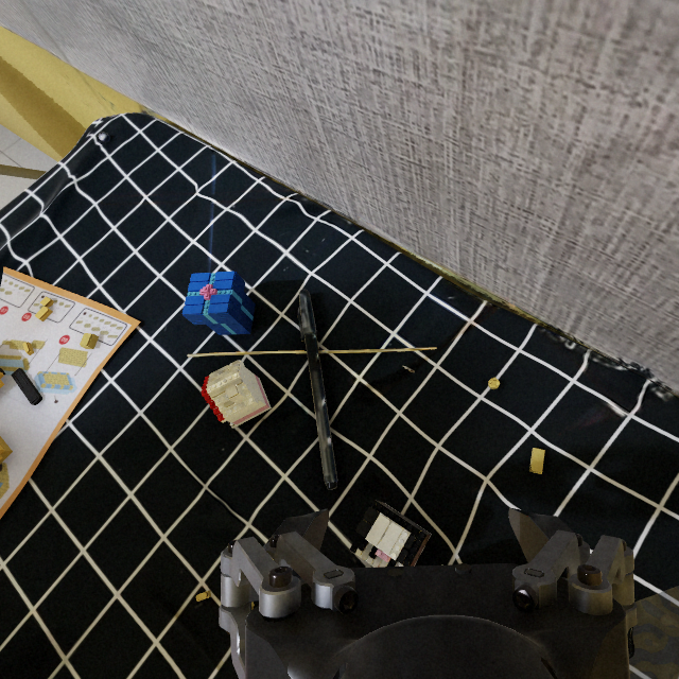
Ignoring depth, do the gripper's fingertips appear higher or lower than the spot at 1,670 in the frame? Higher.
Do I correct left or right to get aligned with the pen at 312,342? left
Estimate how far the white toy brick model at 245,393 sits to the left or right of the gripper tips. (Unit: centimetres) left: 11.5
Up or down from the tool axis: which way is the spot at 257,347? up
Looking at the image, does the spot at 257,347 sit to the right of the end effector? Nope.
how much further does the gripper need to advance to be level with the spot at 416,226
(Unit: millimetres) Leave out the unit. 99
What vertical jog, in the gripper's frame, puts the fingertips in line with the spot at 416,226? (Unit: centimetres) up: 18.2
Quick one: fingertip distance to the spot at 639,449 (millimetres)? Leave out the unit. 160
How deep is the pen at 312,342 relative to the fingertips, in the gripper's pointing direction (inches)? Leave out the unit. 4.0
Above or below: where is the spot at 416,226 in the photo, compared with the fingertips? Above.
